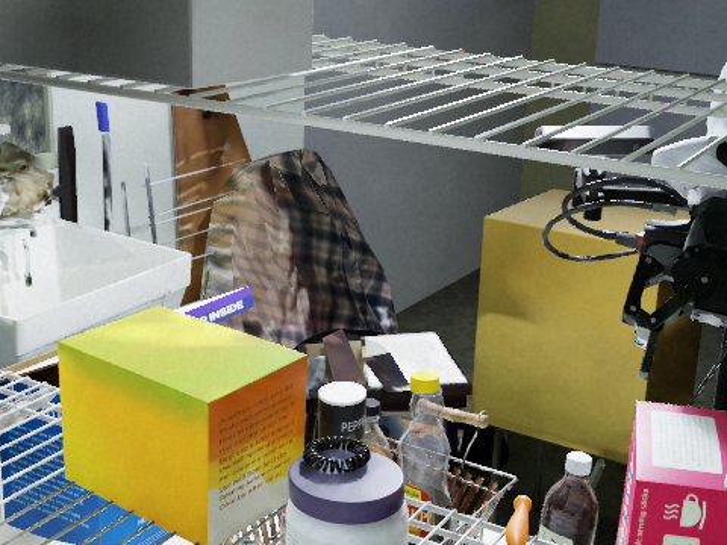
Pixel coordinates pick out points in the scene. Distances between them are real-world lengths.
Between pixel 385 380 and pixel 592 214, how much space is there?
0.912m

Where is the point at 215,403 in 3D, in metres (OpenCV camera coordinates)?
(-0.113, 0.100, 0.863)

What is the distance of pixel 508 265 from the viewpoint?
2.817 metres

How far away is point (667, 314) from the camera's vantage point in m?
0.929

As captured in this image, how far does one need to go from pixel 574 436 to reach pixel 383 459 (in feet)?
6.721

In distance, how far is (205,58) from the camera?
623mm

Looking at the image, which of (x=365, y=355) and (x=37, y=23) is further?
(x=365, y=355)

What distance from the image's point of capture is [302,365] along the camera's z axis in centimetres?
92.8

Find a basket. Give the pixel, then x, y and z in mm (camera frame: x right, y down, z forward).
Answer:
(470, 418), at (146, 200, 1533)

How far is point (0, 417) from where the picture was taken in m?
1.109

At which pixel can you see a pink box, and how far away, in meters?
(667, 464), 0.735 meters

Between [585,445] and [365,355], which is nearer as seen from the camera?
[365,355]

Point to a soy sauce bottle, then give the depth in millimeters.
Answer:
(568, 512), 1309 millimeters

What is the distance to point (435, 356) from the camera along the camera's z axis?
2.620 m

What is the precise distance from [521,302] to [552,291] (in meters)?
0.091

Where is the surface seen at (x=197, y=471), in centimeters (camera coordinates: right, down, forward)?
(-12.9, 15.6, 88.3)

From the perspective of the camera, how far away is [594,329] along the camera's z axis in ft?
8.936

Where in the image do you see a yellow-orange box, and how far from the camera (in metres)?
[165,374], 0.900 metres

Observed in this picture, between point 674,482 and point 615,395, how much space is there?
6.790 ft

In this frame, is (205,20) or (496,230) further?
(496,230)

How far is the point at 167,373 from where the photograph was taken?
90.2 centimetres
